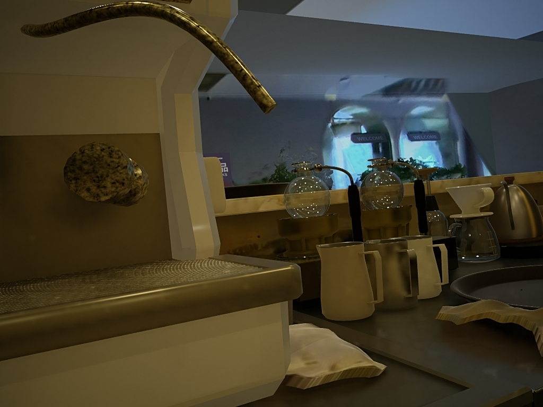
[request] Are the camera and the beige milk pitcher at pixel x=353, y=291 separated by more than 11 inches?
(A) No
(B) Yes
[reply] (B)
[request] Using depth, how far is the point at x=399, y=252 from the white coffee dripper at pixel x=471, y=193?
(A) 18.5 inches
(B) 32.2 inches
(C) 56.0 inches
[reply] (A)
[request] More than 9.9 inches between the camera and the point at x=486, y=320?
(A) No
(B) Yes
[reply] (B)
[request] Need to know the nearer one: the point at x=254, y=268 or the white coffee dripper at pixel x=471, y=193.
(A) the point at x=254, y=268
(B) the white coffee dripper at pixel x=471, y=193
[reply] (A)
[request] Nearer to camera: the siphon coffee maker at pixel x=315, y=198, or the point at x=406, y=401?
(A) the siphon coffee maker at pixel x=315, y=198
(B) the point at x=406, y=401
[reply] (B)
[request] Which of these is closer to the viewer: the point at x=399, y=252 or the point at x=320, y=402?
(A) the point at x=399, y=252
(B) the point at x=320, y=402
[reply] (B)
